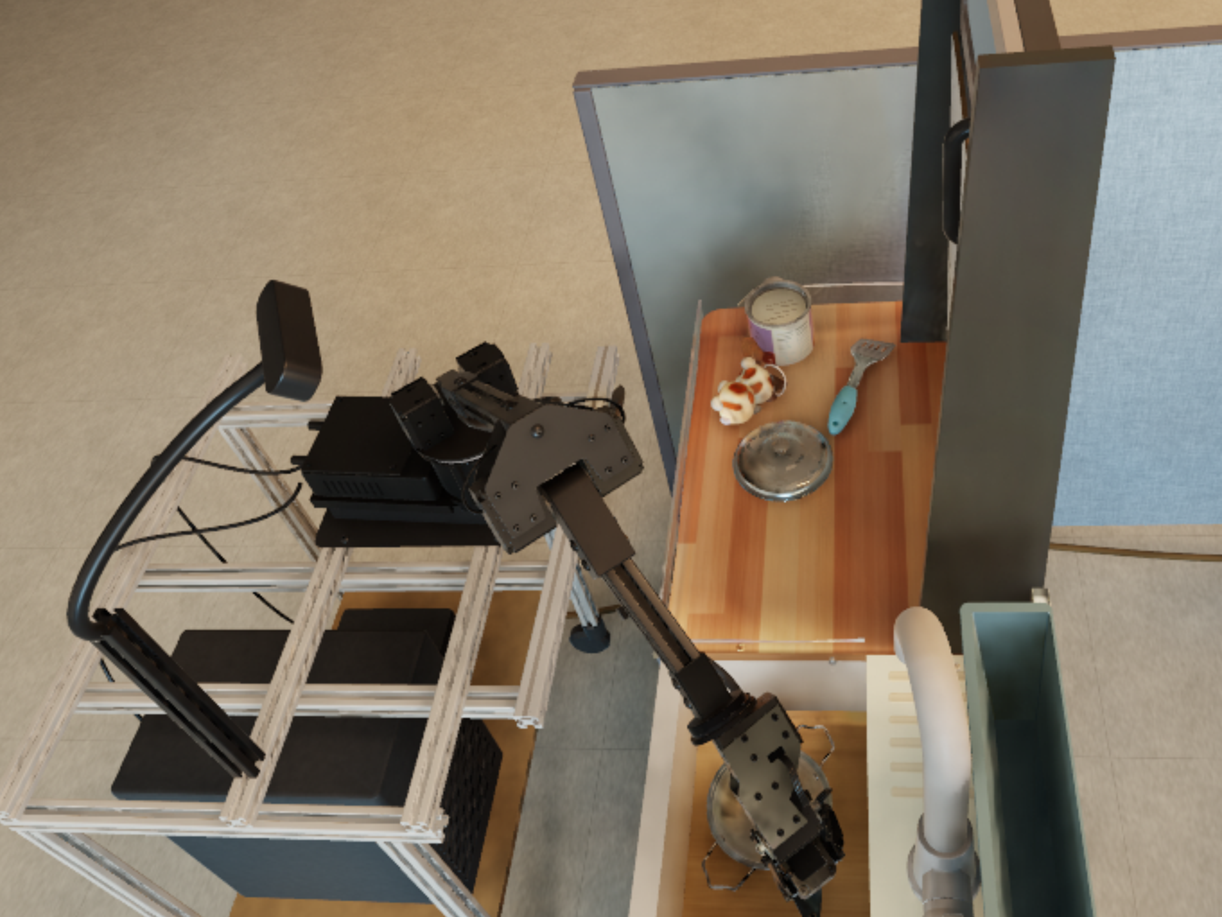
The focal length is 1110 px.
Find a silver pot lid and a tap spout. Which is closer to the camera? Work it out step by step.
Silver pot lid: at (783, 462), depth ≈ 98.5 cm
Tap spout: at (946, 702), depth ≈ 60.0 cm
Depths: 60.0 < 98.5
Closer to the camera: tap spout
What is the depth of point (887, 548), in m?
0.925
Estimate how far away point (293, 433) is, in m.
1.835
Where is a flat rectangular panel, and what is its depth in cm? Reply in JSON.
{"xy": [998, 27], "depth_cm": 57.4}
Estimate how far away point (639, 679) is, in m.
1.446
